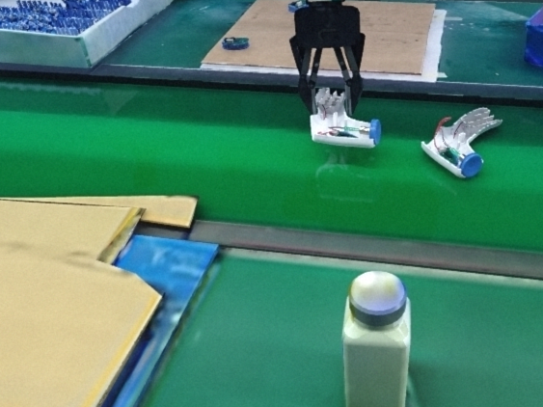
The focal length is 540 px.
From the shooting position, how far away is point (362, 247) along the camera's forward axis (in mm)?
564

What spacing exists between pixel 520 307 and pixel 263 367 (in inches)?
9.70

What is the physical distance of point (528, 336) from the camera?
454 mm

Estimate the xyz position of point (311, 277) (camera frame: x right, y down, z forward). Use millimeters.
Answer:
(41, 76, 546)

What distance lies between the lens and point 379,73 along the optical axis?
0.849 m

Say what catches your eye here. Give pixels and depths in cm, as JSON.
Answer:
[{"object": "flat carton", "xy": [164, 207], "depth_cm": 63.6}, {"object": "small white bottle", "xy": [364, 381], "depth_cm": 38.7}]

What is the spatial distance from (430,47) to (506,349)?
608mm

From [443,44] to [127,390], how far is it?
751mm

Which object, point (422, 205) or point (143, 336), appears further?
point (422, 205)

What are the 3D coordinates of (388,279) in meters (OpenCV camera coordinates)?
(0.081, 0.053, 0.363)

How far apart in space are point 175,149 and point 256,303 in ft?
1.021

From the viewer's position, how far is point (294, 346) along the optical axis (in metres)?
0.481

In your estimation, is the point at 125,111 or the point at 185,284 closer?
the point at 185,284

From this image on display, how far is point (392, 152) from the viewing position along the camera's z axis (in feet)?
2.300

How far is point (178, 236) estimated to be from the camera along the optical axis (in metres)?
0.613

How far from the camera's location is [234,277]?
560 millimetres

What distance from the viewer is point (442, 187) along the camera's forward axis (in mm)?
632

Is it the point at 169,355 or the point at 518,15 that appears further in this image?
the point at 518,15
